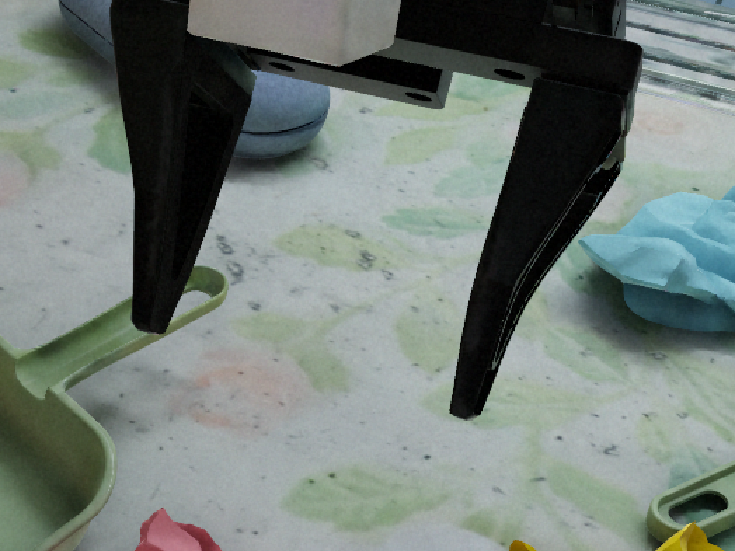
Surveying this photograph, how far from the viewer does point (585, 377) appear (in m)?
0.531

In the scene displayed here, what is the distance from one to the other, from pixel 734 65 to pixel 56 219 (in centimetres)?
35.1

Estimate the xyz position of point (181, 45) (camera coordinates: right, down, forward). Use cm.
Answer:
(-4.1, -5.1, 32.8)

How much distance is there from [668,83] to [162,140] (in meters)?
0.428

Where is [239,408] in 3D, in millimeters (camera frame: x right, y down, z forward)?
(-43, 45, 498)

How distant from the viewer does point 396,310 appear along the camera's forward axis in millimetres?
551

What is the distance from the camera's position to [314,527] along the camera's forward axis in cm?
45.7

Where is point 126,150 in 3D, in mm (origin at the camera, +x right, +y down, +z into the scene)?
(-101, -53, 619)

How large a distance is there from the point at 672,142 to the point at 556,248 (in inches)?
13.08

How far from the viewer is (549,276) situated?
0.578 meters

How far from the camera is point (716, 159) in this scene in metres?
0.662

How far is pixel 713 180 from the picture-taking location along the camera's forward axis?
64.7 centimetres

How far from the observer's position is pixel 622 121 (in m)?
0.315

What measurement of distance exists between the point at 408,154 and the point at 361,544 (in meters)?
0.230

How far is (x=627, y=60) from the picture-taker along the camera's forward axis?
12.12 inches

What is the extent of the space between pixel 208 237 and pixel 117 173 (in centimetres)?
5.8

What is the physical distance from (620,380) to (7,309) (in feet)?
0.725

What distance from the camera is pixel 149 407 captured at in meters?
0.493
